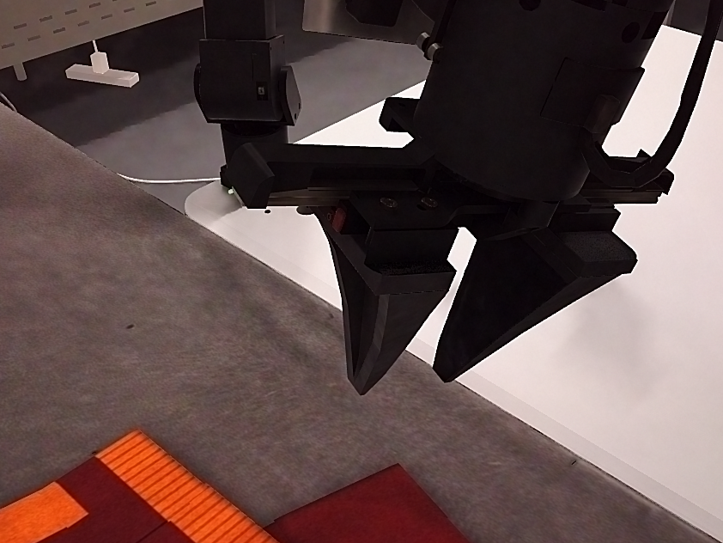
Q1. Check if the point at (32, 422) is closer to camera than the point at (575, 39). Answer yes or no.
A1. no

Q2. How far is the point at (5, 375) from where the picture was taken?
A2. 62.3 cm

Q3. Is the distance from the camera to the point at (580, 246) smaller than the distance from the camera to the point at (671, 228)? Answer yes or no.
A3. yes

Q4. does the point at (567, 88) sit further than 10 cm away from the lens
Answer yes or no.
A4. yes

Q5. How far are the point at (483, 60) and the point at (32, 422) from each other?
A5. 46.5 cm

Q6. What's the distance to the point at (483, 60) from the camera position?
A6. 23.1 cm

